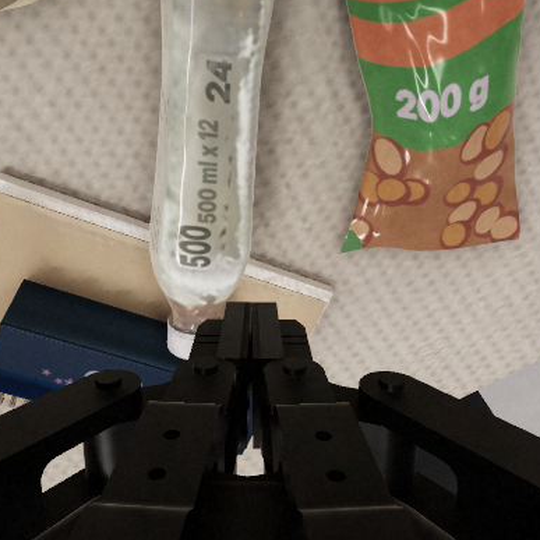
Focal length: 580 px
The arm brings its fingertips to the clear plastic bottle seen at x=211, y=73 by translating the gripper 1.9 cm to the left, 7.2 cm up and 12.7 cm forward.
Looking down the gripper's axis, the fingertips are behind point x=235, y=78 by 13.2 cm.
Along its own axes, the gripper should go toward point x=235, y=78 by 0.9 cm to the left and 7.0 cm up.
